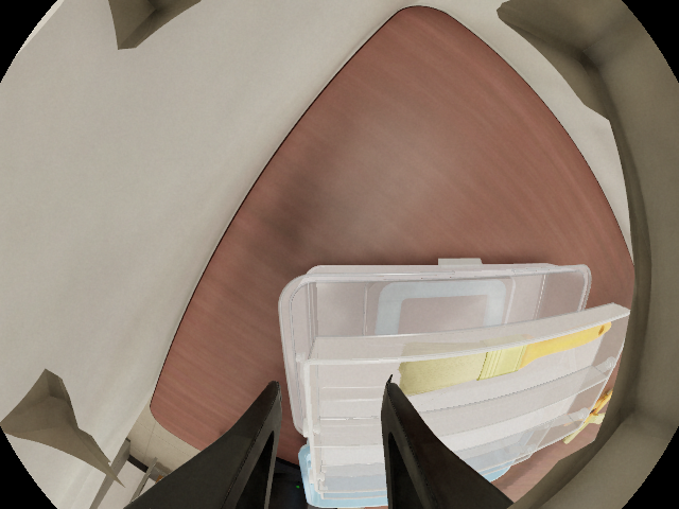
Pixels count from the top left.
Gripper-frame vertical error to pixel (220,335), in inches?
down by 2.8 inches

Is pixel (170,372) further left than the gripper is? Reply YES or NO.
YES

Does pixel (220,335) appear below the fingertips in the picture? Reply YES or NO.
NO

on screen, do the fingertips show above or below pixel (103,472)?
above

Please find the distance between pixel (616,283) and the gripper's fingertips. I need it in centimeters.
41.3 centimeters

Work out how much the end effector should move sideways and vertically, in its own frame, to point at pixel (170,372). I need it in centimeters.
left by 19.2 centimeters, then down by 13.0 centimeters

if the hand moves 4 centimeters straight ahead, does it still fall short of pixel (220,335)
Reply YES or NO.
YES

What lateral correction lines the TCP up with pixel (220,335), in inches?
left by 4.4 inches

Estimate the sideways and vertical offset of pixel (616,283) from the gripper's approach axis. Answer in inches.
right by 15.4 inches, then down by 1.4 inches

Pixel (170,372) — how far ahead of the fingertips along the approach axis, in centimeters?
9.5 centimeters

